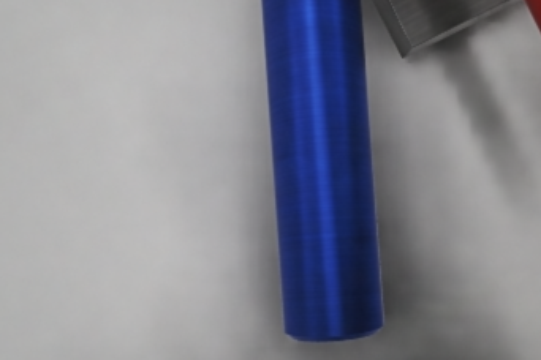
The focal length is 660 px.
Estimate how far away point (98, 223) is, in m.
0.192
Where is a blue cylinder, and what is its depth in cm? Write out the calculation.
Location: (334, 111)
Endpoints: (269, 117), (368, 110)
Size in pixels = √((368 - 269)² + (117 - 110)²) = 99 px
Real size ≈ 2.7 cm
Distance from the camera = focal length · real size / size in pixels = 660 · 2.7 / 99 = 18.0 cm
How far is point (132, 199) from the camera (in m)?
0.193
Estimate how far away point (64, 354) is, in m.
0.190
